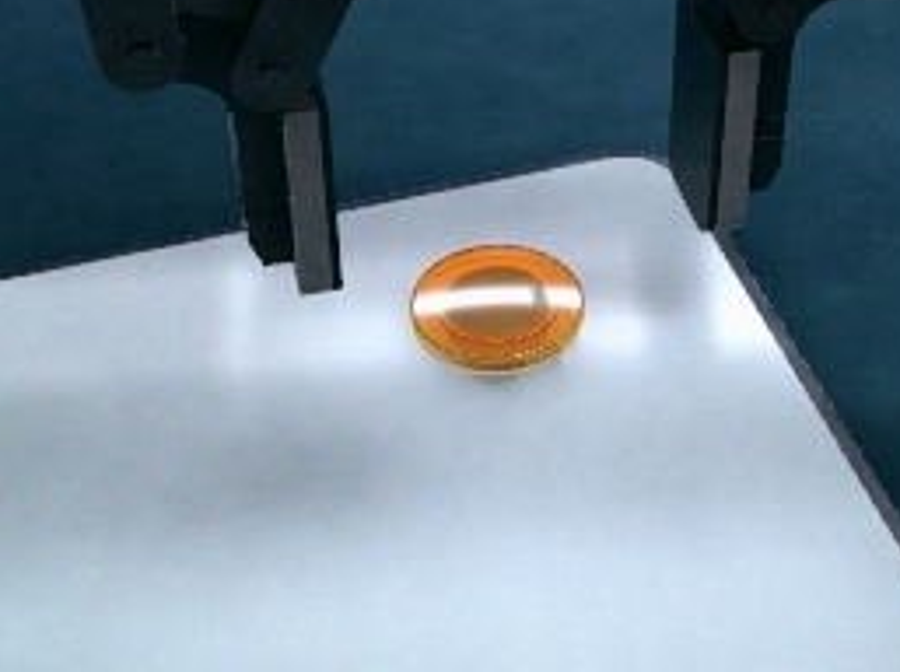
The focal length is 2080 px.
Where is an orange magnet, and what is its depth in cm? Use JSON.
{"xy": [467, 327], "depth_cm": 34.6}
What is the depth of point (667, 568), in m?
0.314
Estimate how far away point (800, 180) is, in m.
0.399
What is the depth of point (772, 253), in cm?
38.1
